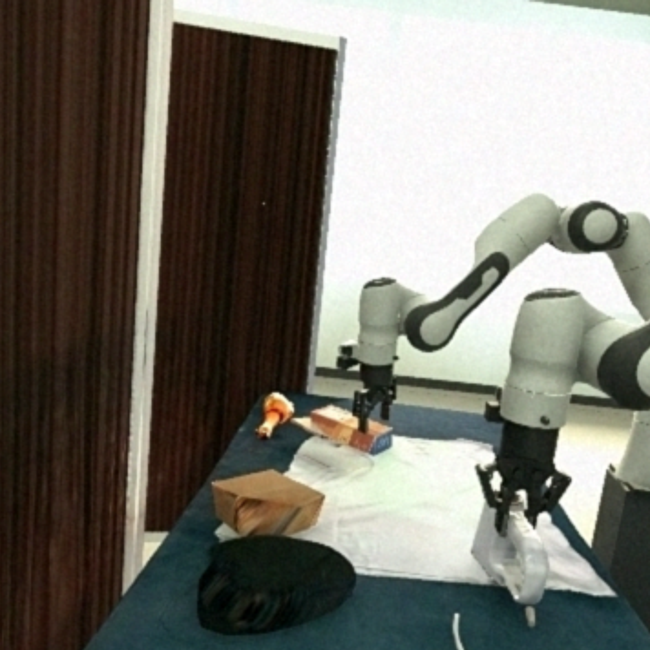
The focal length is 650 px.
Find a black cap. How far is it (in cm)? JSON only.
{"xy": [276, 588], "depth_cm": 79.9}
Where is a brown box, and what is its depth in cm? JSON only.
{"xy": [293, 506], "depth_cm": 102.6}
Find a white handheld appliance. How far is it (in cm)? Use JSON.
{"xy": [526, 563], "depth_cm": 82.8}
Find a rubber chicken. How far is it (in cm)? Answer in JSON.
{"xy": [278, 408], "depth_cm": 159.2}
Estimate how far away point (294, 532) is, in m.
1.048
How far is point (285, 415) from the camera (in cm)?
160.1
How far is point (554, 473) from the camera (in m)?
0.905
